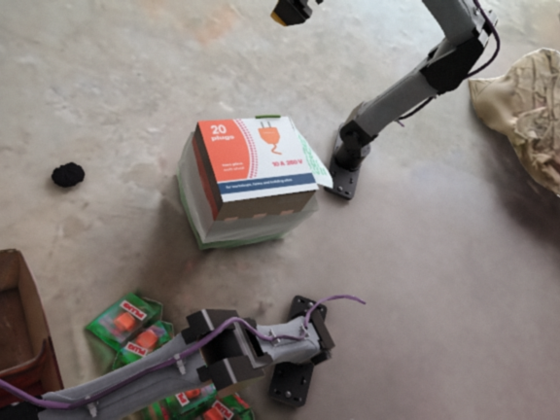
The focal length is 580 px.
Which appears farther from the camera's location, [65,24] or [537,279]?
[537,279]

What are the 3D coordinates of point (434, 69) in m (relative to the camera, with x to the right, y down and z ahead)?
(0.264, -0.240, 0.994)

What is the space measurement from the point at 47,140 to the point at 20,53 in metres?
0.216

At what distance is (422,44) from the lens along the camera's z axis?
1627 millimetres

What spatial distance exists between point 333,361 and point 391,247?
0.298 meters

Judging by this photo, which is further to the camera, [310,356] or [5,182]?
[5,182]

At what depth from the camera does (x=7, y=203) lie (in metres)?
1.045

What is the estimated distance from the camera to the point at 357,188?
1.313m

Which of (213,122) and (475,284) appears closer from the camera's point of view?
(213,122)

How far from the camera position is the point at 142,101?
124.0 cm

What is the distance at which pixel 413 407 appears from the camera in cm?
110.5

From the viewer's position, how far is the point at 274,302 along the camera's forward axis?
3.665ft

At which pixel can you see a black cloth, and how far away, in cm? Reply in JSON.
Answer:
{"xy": [69, 172], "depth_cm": 108.9}

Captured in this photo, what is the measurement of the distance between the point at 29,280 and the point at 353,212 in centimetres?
67.6

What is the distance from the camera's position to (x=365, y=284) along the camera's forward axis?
1.200 m

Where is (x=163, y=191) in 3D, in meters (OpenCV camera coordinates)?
(-0.230, -0.038, 1.155)

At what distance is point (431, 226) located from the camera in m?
1.328

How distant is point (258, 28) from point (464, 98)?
586mm
